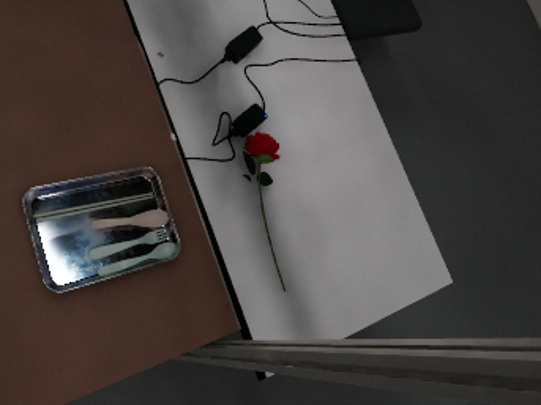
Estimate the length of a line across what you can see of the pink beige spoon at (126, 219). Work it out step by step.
Real size: about 14.3 cm
Endpoints: (93, 221), (168, 217)
Apparent size = sqrt((168 - 93)^2 + (221 - 217)^2) = 75 px
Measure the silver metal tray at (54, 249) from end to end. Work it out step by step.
Real size: about 25.6 cm
Endpoints: (33, 244), (168, 205)
Apparent size = sqrt((168 - 33)^2 + (244 - 205)^2) = 141 px
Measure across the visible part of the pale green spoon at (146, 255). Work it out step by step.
Real size: about 15.3 cm
Endpoints: (97, 272), (174, 246)
Apparent size = sqrt((174 - 97)^2 + (272 - 246)^2) = 81 px
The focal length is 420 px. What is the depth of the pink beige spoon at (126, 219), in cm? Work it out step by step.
Depth = focal length * real size / apparent size = 420 * 14.3 / 75 = 80.1 cm
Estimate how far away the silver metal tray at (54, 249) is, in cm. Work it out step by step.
Depth = focal length * real size / apparent size = 420 * 25.6 / 141 = 76.3 cm
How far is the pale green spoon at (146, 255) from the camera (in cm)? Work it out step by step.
Depth = focal length * real size / apparent size = 420 * 15.3 / 81 = 79.3 cm
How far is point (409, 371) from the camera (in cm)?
42.3
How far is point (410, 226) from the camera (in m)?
1.104
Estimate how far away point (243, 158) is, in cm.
96.7
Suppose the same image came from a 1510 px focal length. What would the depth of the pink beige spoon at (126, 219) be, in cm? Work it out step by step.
Depth = focal length * real size / apparent size = 1510 * 14.3 / 75 = 287.9 cm
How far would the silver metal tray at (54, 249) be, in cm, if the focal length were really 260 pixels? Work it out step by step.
Depth = focal length * real size / apparent size = 260 * 25.6 / 141 = 47.2 cm
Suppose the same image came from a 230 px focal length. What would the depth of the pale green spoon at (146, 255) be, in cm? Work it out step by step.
Depth = focal length * real size / apparent size = 230 * 15.3 / 81 = 43.4 cm
